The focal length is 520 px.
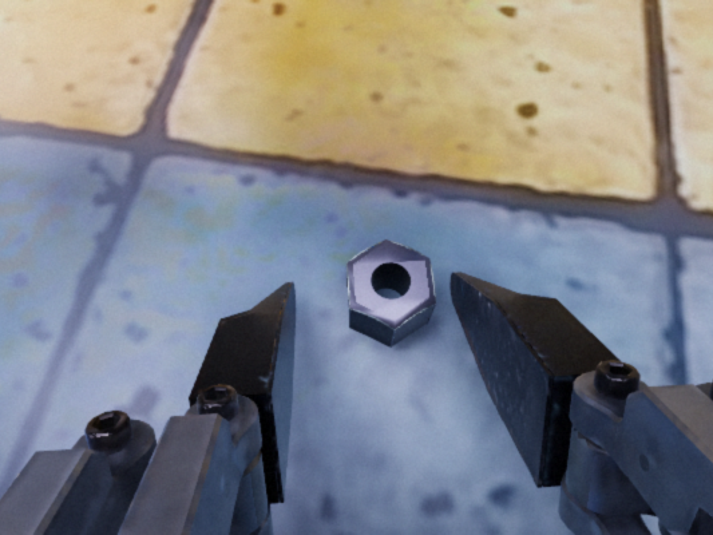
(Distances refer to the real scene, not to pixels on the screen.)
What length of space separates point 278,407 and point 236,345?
0.52 inches

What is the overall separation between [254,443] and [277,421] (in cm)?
1.2

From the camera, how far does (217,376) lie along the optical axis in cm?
7.9

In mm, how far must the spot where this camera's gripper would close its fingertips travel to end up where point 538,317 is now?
50

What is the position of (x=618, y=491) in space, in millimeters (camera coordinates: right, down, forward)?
(34, 29, 70)

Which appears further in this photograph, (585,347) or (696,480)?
(585,347)

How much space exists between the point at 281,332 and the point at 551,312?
49 millimetres

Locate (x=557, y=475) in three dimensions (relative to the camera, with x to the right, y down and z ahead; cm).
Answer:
(3.1, 3.3, 8.3)

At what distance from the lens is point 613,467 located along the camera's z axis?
0.225 ft

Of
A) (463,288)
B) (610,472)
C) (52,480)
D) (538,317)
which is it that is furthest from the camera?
(463,288)

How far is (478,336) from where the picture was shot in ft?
0.370

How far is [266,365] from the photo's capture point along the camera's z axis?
0.268 ft

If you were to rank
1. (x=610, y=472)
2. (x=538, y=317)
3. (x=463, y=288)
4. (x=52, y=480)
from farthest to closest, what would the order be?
(x=463, y=288), (x=538, y=317), (x=610, y=472), (x=52, y=480)

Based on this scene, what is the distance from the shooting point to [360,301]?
122 millimetres

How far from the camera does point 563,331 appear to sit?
0.292ft

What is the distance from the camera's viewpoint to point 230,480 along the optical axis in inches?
2.33

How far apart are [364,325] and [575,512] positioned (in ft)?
0.212

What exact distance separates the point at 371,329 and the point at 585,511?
2.56 inches

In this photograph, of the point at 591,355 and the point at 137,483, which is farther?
the point at 591,355

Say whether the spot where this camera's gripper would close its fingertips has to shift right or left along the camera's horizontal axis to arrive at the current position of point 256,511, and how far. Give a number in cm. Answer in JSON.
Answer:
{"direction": "left", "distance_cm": 1.8}

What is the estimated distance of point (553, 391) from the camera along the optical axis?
77 mm

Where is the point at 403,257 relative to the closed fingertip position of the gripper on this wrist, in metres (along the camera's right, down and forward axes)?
(0.007, -0.007, -0.008)

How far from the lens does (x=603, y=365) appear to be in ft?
0.232

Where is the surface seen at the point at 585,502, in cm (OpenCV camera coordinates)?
(3.1, 3.2, 7.3)

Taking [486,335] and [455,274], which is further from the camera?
[455,274]
